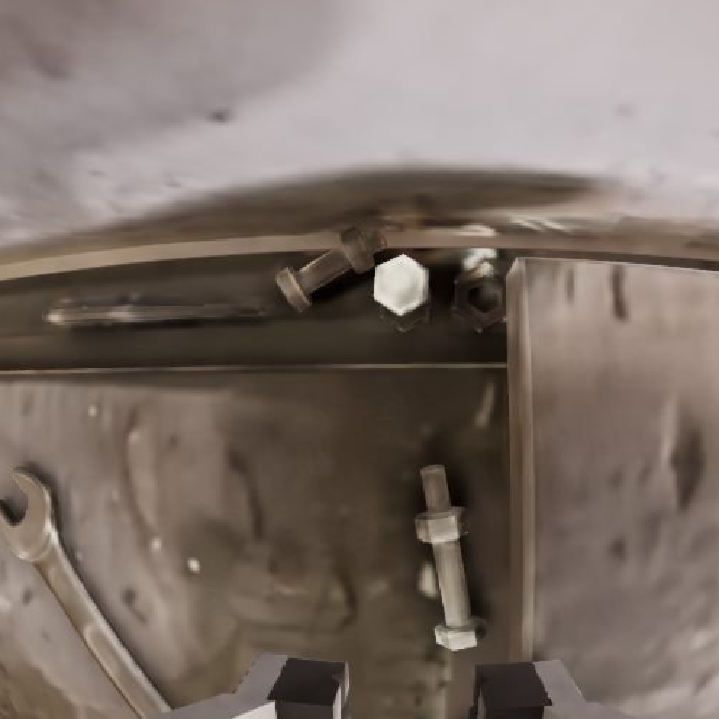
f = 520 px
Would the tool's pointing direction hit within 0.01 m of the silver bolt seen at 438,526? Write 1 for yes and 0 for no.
0
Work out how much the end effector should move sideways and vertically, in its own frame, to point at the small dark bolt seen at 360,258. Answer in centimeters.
1.5 cm to the left, 9.2 cm up.
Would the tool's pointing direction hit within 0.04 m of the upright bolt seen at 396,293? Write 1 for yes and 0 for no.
0
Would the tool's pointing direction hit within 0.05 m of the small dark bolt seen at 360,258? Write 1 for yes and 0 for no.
0
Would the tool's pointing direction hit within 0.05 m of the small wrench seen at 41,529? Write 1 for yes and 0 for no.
0
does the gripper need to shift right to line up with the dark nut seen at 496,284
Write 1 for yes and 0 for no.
1
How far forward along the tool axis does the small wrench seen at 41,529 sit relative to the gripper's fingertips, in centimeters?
4.1 cm.
